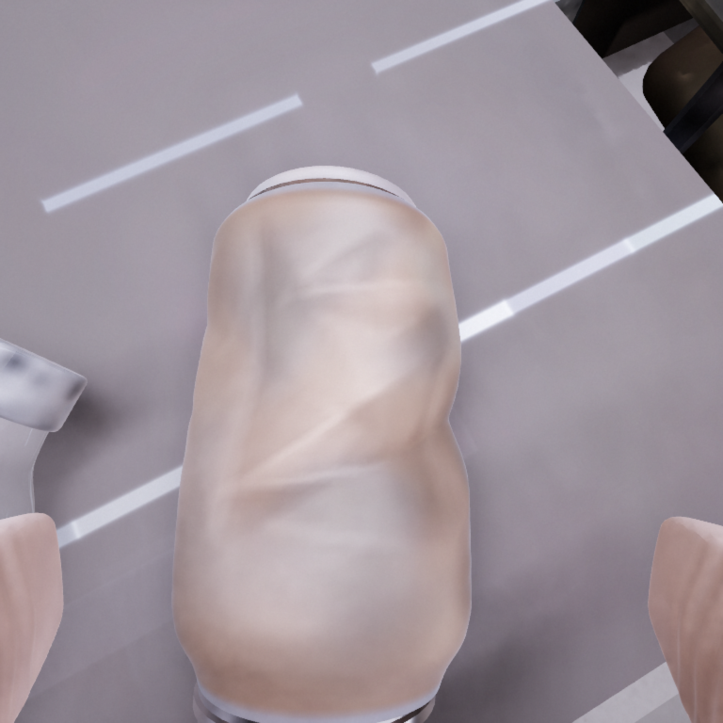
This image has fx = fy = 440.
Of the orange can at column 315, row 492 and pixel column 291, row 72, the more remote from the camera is pixel column 291, row 72.
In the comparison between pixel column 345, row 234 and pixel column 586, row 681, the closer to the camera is pixel column 345, row 234.
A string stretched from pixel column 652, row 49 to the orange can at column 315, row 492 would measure 175.8 cm.
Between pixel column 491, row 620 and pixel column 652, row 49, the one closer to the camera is pixel column 491, row 620.
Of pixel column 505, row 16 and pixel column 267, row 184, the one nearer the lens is pixel column 267, row 184.
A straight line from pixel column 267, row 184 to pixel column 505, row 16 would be 16.1 cm long.
